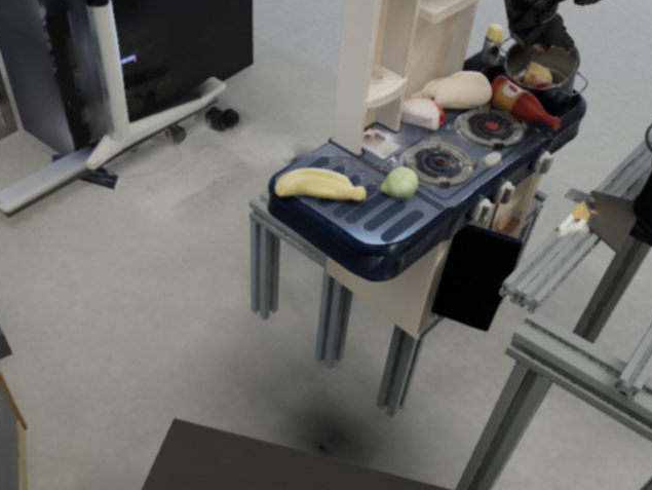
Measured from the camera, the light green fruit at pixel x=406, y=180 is 78.8 centimetres away.
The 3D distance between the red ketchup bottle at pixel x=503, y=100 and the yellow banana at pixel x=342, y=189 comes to 28.7 centimetres.
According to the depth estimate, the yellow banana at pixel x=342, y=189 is 78.1 centimetres from the camera.
